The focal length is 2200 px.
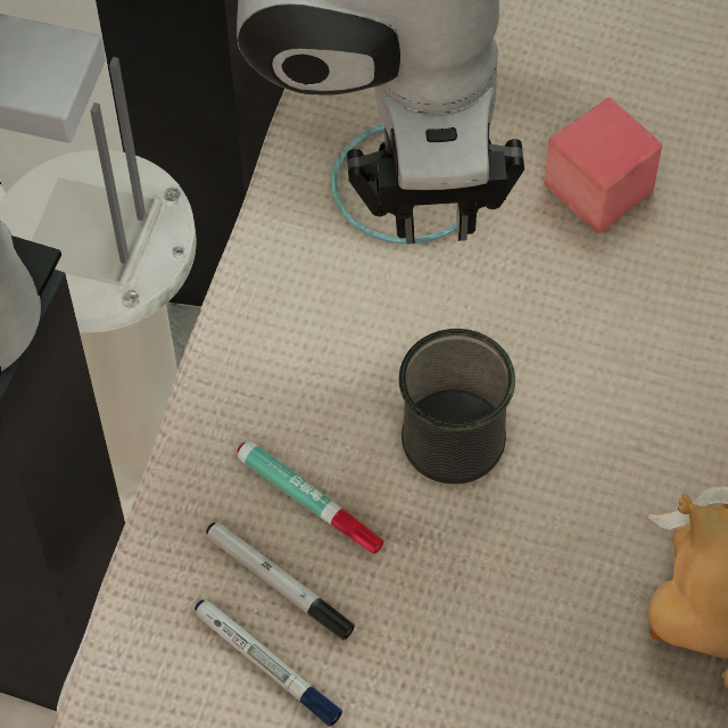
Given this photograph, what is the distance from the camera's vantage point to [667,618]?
5.419 ft

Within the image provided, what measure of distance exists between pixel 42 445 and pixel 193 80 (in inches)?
18.14

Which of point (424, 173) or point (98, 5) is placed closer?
point (424, 173)

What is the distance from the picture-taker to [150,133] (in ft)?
7.649

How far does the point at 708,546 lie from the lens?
162.2cm

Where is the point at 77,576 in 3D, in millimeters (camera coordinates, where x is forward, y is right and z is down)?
(2179, -283, 210)

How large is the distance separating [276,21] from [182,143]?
34.33 inches

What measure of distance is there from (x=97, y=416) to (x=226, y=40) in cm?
38.8

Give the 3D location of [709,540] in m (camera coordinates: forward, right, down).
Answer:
(1.620, 0.254, 0.130)

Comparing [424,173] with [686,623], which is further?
[686,623]

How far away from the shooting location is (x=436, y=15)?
57.32 inches

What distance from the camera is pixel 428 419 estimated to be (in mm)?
1683

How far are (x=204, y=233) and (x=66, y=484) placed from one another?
0.496m

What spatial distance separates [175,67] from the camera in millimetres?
2213

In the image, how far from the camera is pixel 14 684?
240.8cm

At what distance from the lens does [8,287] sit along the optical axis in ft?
5.865

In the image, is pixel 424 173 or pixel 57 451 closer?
pixel 424 173
